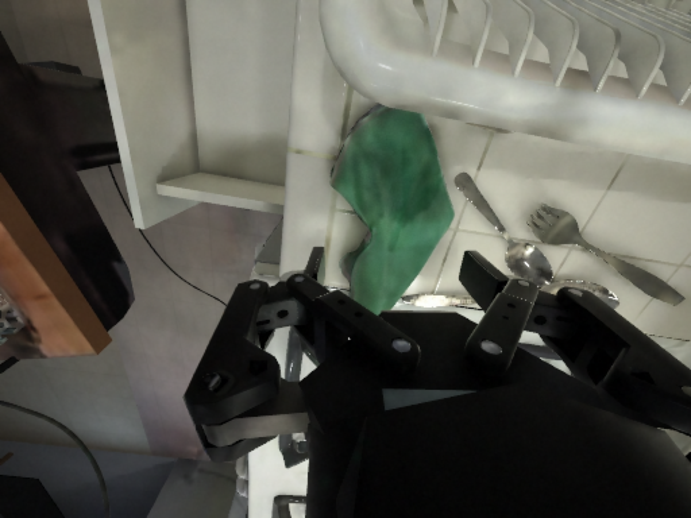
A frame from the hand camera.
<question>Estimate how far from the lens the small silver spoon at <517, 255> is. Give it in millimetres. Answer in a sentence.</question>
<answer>By my estimate, the small silver spoon at <517, 255> is 238 mm from the camera.</answer>
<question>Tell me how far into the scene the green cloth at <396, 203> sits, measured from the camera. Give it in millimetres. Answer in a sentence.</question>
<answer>From where the picture was taken, the green cloth at <396, 203> is about 185 mm away.</answer>
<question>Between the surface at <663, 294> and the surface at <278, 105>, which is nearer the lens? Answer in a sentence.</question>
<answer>The nearer to the camera, of the surface at <278, 105> and the surface at <663, 294>, is the surface at <663, 294>.</answer>
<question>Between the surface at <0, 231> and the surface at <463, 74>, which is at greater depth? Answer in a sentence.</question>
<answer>Depth comparison of the surface at <0, 231> and the surface at <463, 74>: the farther is the surface at <0, 231>.</answer>
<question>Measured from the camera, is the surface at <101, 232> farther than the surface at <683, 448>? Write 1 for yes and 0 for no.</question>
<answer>1</answer>
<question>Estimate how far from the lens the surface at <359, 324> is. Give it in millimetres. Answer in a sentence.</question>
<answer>The distance from the camera to the surface at <359, 324> is 81 mm.</answer>
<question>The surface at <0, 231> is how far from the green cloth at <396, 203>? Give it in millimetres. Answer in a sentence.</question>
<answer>As the crow flies, the green cloth at <396, 203> to the surface at <0, 231> is 415 mm.</answer>
